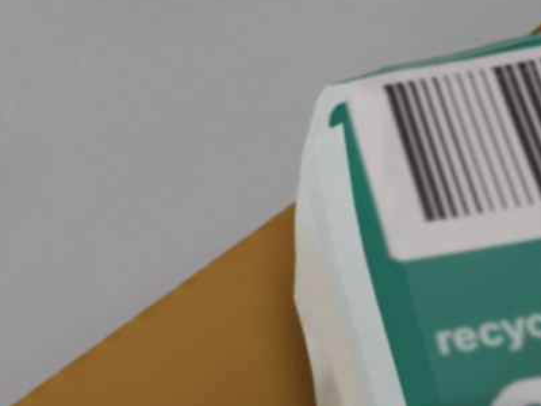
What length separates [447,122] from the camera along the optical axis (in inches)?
4.51

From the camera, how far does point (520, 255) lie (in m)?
0.11

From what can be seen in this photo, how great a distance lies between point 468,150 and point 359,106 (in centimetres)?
1.1

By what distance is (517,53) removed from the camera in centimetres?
11.9

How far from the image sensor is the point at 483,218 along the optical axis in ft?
0.35

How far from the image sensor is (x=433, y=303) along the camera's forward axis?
4.07 inches

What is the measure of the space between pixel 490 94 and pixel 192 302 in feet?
0.18

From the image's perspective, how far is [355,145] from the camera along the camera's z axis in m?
0.11

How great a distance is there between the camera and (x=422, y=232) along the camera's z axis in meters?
0.11

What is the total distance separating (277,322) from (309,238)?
0.03 meters

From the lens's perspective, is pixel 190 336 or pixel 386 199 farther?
pixel 190 336

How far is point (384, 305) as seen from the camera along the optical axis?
104mm

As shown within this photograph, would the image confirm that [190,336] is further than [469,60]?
Yes

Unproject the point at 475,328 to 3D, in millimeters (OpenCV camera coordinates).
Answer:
(17, 10, 102)

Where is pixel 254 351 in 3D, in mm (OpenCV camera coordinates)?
(-2, 18, 151)

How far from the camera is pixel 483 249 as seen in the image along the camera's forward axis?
0.11 m

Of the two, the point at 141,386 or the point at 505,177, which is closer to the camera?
the point at 505,177

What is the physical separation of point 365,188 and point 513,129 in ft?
0.05

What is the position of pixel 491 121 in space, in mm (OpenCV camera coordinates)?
(21, -8, 115)
